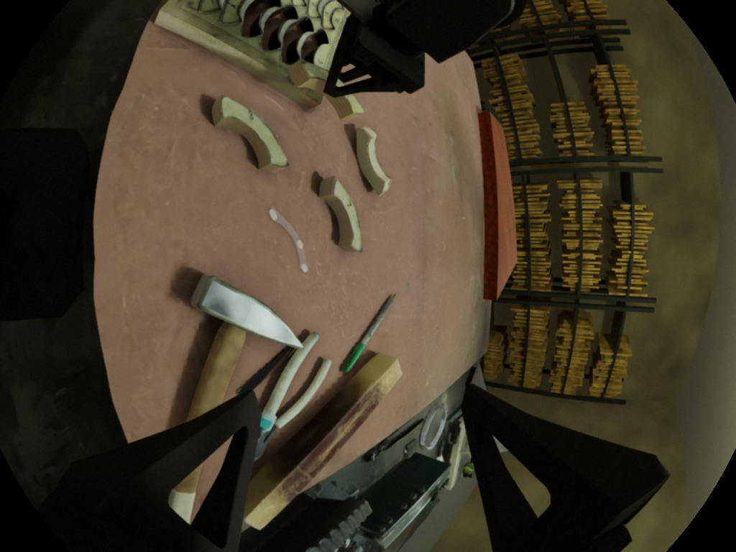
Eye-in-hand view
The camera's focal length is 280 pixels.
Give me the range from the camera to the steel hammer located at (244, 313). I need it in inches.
8.4 in.
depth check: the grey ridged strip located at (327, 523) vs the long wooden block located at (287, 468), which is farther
The grey ridged strip.
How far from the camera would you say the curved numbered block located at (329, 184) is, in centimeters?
29.6 cm.
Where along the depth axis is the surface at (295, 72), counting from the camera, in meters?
0.211 m.
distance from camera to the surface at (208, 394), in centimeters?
19.2 cm.
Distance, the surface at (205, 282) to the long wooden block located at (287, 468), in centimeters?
20.9 cm.
